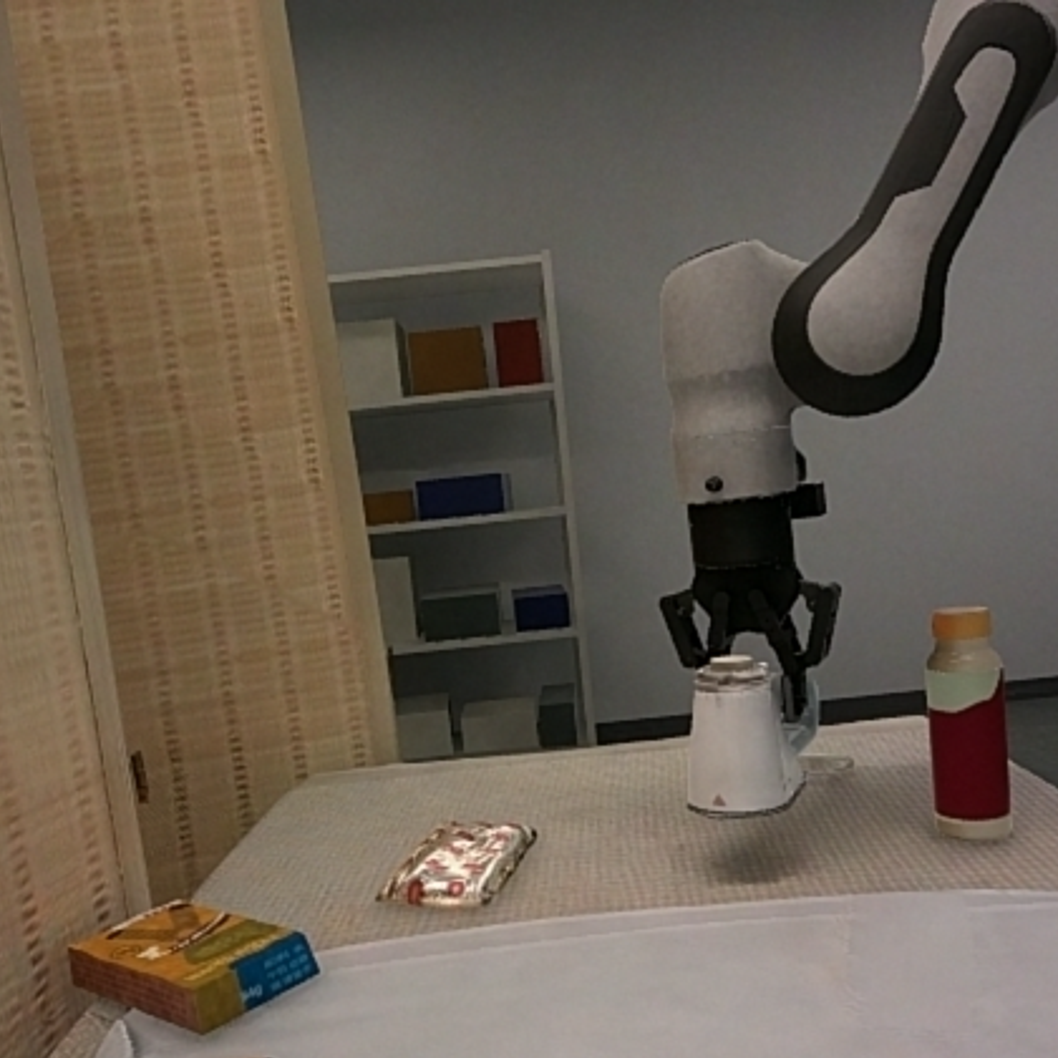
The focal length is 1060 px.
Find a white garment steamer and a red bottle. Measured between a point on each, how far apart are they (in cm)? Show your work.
White garment steamer: at (729, 774), depth ≈ 73.3 cm
Red bottle: at (971, 699), depth ≈ 76.6 cm
Gap in the image plane ≈ 18.7 cm
Depth gap = 76.6 - 73.3 = 3.3 cm
Total distance = sqrt(gap in the image plane^2 + depth gap^2) = sqrt(18.7^2 + 3.3^2) = 19.0 cm
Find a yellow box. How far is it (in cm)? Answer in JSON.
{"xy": [159, 958], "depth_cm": 65.5}
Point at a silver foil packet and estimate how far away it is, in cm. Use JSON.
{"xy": [489, 850], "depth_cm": 83.0}
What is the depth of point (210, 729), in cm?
119.7
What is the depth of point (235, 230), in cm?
114.1
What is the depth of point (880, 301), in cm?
62.9
